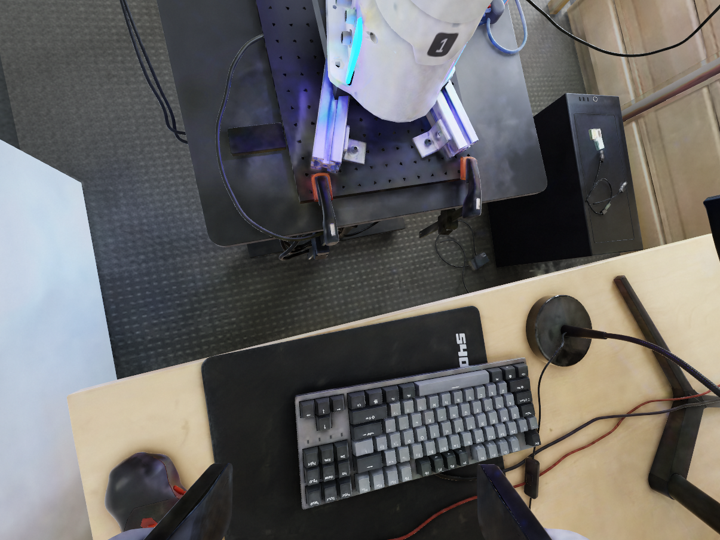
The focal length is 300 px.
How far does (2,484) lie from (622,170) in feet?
5.832

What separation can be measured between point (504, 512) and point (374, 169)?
45.0 centimetres

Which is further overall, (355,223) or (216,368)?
(355,223)

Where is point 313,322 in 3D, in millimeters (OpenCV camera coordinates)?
(-177, 206, 1160)

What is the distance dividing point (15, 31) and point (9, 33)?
1.9 centimetres

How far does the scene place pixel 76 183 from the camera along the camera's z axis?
0.989 metres

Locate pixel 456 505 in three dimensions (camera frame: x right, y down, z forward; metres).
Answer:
(0.142, 0.345, 0.429)

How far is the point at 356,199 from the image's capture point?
0.474m

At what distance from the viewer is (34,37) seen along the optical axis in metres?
1.030

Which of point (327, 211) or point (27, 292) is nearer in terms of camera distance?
point (327, 211)

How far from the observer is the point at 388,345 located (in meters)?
0.431

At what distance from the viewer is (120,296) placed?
1023mm

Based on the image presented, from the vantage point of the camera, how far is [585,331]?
444 mm

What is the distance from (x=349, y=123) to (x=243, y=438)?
1.532ft

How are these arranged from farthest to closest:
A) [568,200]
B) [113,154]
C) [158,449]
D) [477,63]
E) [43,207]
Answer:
[113,154] → [568,200] → [43,207] → [477,63] → [158,449]

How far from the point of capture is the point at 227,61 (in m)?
0.444

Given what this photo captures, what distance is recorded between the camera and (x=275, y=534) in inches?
14.85

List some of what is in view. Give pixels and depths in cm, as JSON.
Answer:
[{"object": "black desk lamp", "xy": [562, 319], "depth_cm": 48.5}, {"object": "inline cable switch", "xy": [529, 479], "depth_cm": 45.6}, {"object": "black cable", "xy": [553, 442], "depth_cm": 48.2}]
